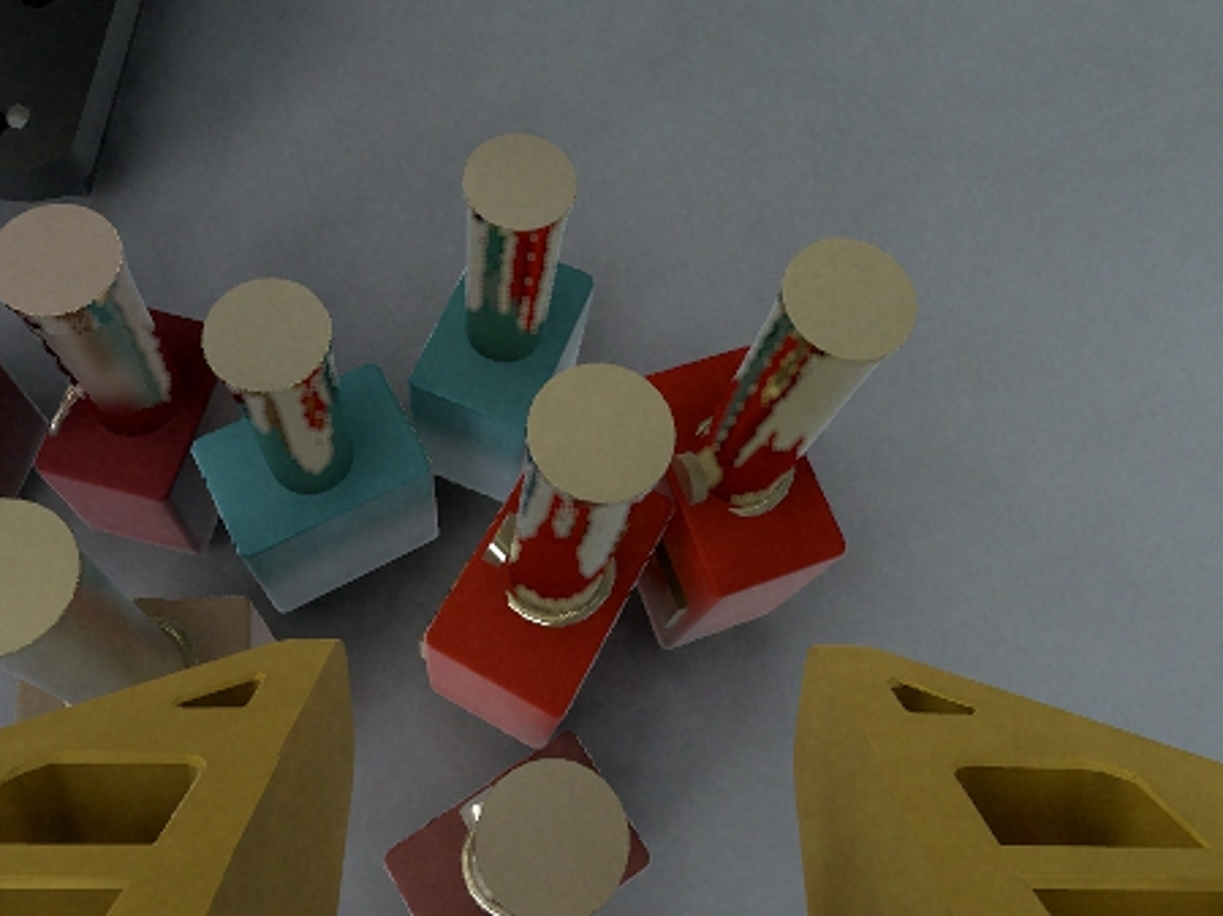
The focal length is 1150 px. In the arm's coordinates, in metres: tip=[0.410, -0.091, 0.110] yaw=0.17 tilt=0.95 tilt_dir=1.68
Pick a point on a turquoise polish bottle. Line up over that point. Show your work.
Turquoise polish bottle: pixel (349, 544)
Spot straight below the gripper: (520, 773)
Gap right in the image ≈ -0.027 m
Gap up in the image ≈ 0.035 m
Image right, in the arm's axes = (cos(yaw), sin(yaw)) = (cos(0.17), sin(0.17)) = (0.986, 0.169)
Image up, in the arm's axes = (-sin(yaw), cos(yaw)) = (-0.169, 0.986)
Move = gap right * image right + gap up * image up = -0.027 * (0.986, 0.169) + 0.035 * (-0.169, 0.986) = (-0.033, 0.030) m
Goal = tip + move = (0.410, -0.091) + (-0.033, 0.030) = (0.377, -0.061) m
Length of the move = sqrt((-0.033)^2 + 0.030^2) = 0.045 m
Lined up to begin with (within 0.02 m)? 0.045 >= 0.02, so no
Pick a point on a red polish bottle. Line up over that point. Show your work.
Red polish bottle: pixel (482, 634)
Spot straight below the gripper: (520, 773)
Gap right in the image ≈ -0.006 m
Gap up in the image ≈ 0.017 m
Image right, in the arm's axes = (cos(yaw), sin(yaw)) = (cos(0.17), sin(0.17)) = (0.986, 0.169)
Image up, in the arm's axes = (-sin(yaw), cos(yaw)) = (-0.169, 0.986)
Move = gap right * image right + gap up * image up = -0.006 * (0.986, 0.169) + 0.017 * (-0.169, 0.986) = (-0.009, 0.016) m
Goal = tip + move = (0.410, -0.091) + (-0.009, 0.016) = (0.401, -0.075) m
Length of the move = sqrt((-0.009)^2 + 0.016^2) = 0.018 m
Lined up to begin with (within 0.02 m)? 0.018 < 0.02, so yes
